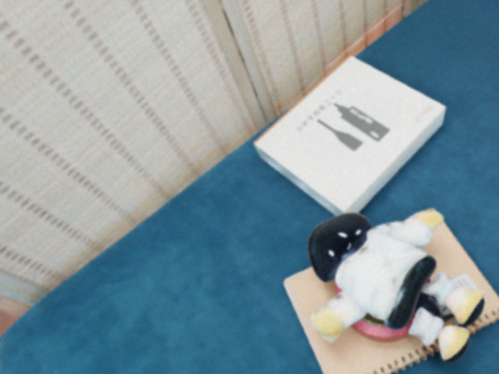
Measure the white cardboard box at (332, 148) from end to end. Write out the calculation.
Actual size ≈ 20.7 cm
Edge pixels: (297, 186), (397, 81)
Apparent size = √((397 - 297)² + (186 - 81)²) = 145 px
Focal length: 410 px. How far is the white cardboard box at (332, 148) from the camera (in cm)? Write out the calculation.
Distance = focal length · actual size / apparent size = 410 · 20.7 / 145 = 58.5 cm
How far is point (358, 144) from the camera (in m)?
0.542
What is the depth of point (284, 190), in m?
0.577
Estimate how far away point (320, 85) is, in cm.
60.0
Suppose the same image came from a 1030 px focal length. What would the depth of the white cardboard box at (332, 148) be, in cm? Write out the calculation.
Distance = focal length · actual size / apparent size = 1030 · 20.7 / 145 = 147.0 cm
